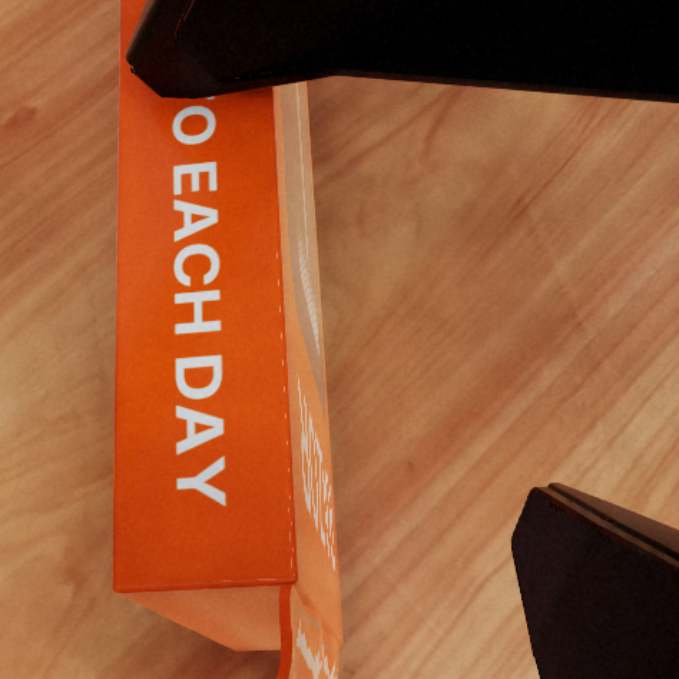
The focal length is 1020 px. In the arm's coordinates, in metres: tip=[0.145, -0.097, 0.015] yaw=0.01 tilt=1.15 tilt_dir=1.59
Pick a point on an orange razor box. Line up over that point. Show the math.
Orange razor box: at (228, 252)
Going straight down, the gripper lands at: (197, 512)
Error right in the picture ≈ 0.004 m
Error up in the picture ≈ 0.036 m
Picture right, in the arm's axes = (cos(yaw), sin(yaw)) = (cos(0.01), sin(0.01)) = (1.000, 0.010)
Picture up, in the arm's axes = (-sin(yaw), cos(yaw)) = (-0.010, 1.000)
Move = error right × picture right + error up × picture up = 0.004 × (1.000, 0.010) + 0.036 × (-0.010, 1.000) = (0.004, 0.036) m
New position = tip + move = (0.145, -0.097) + (0.004, 0.036) = (0.149, -0.061) m
Distance to move = √(0.004² + 0.036²) = 0.036 m
Lined up before the move (within 0.02 m)? 0.036 ≥ 0.02, so no
